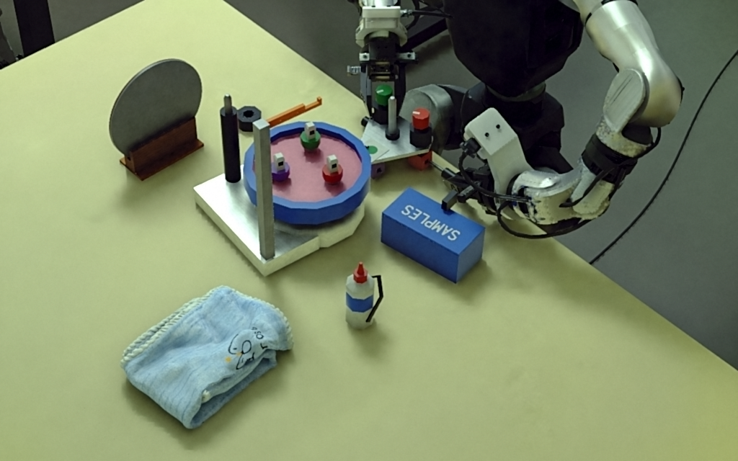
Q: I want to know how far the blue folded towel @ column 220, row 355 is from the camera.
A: about 151 centimeters
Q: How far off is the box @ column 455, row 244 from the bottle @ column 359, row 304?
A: about 15 centimeters
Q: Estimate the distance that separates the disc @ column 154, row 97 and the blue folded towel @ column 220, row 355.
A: about 40 centimeters
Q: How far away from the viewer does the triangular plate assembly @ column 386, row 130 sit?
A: about 179 centimeters
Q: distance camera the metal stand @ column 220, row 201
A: about 172 centimeters
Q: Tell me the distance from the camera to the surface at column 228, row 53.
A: about 197 centimeters
